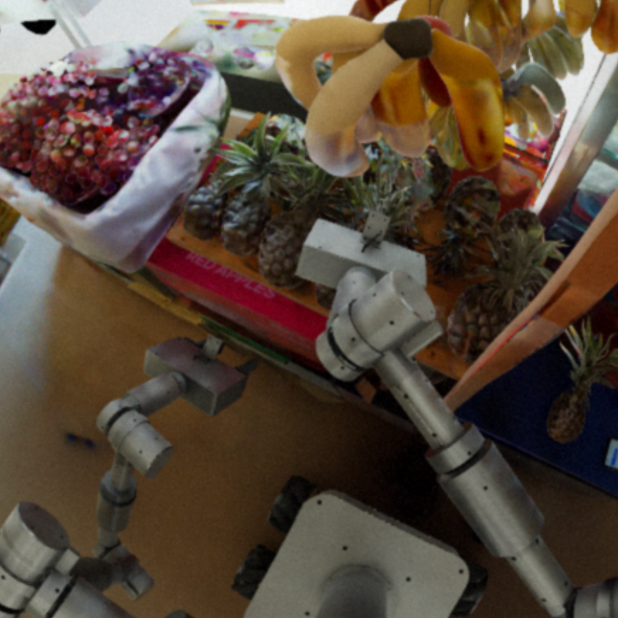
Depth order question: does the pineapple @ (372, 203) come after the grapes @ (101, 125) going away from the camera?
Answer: no
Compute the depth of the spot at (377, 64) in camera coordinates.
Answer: 265 mm
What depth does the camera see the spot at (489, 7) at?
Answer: 437 mm
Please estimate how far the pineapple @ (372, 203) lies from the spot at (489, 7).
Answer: 331 mm
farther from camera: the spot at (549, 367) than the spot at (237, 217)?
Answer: yes
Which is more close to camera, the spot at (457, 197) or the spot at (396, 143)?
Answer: the spot at (396, 143)
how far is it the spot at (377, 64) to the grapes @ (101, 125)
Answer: 701 mm
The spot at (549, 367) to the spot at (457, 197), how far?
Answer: 582 mm
